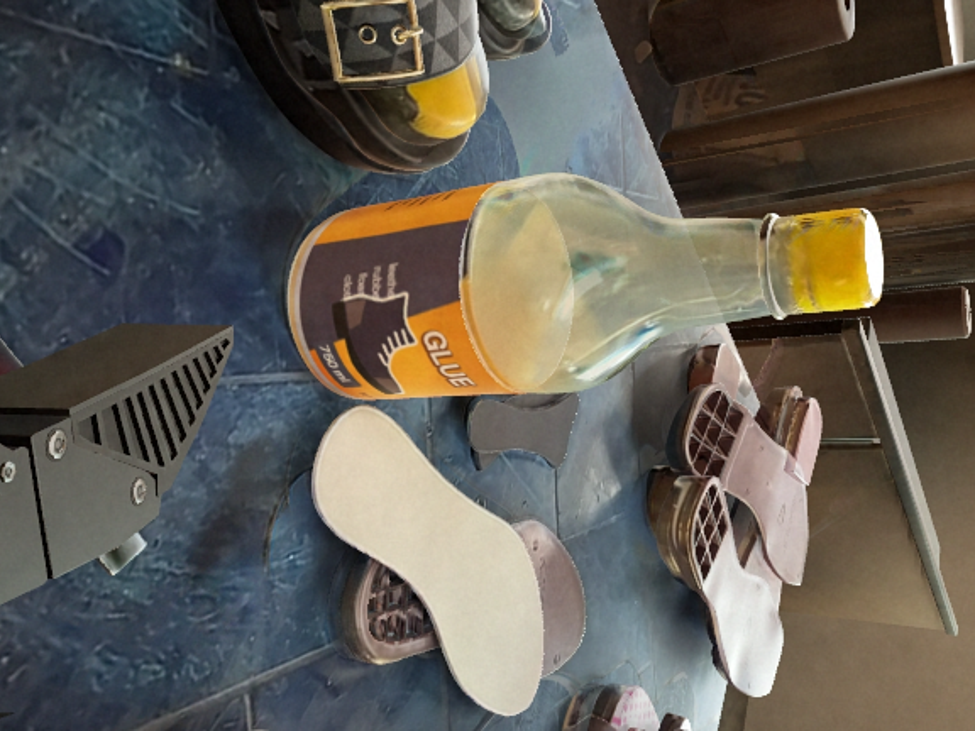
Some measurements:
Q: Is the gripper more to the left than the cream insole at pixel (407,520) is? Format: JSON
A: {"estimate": true}
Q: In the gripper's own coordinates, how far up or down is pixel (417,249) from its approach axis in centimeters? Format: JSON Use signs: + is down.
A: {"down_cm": 3.8}
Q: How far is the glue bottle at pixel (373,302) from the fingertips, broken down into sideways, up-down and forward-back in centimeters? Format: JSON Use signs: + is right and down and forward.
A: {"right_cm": 1.5, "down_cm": 6.0, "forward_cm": 12.6}
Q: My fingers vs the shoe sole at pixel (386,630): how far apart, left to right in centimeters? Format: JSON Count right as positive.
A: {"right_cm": 0.9}
